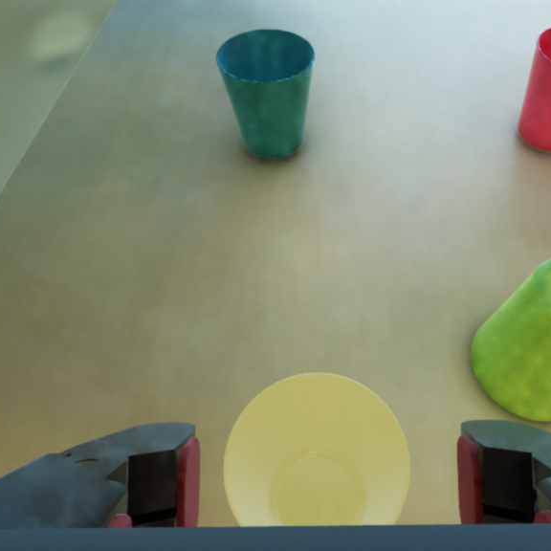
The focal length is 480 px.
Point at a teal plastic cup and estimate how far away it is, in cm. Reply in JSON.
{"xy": [272, 113], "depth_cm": 37.7}
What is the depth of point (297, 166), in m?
0.420
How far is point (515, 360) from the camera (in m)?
0.269
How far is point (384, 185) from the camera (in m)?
0.408
